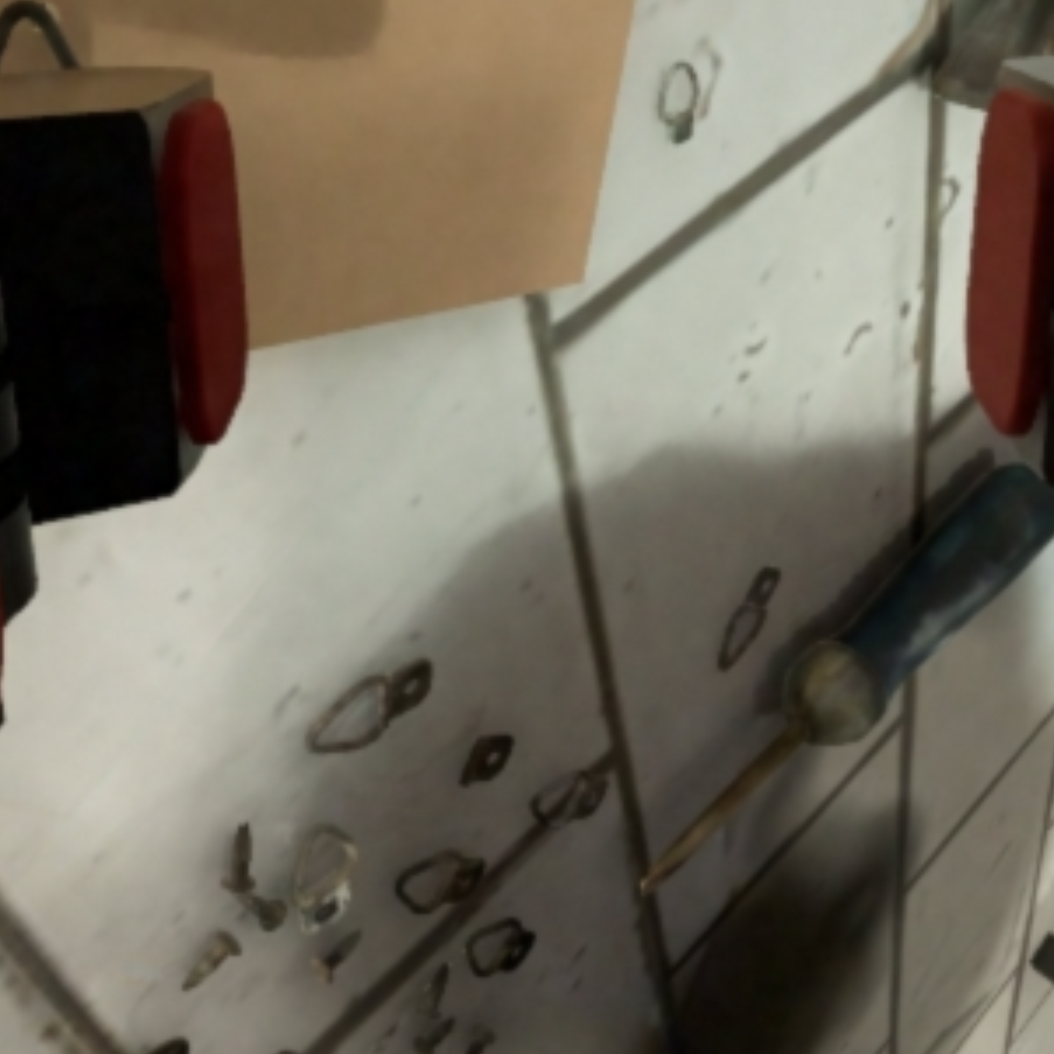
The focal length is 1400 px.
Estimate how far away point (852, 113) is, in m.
0.31
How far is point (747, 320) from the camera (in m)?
0.31
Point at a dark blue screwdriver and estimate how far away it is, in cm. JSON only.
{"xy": [1006, 502], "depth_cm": 42.9}
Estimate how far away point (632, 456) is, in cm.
30.3
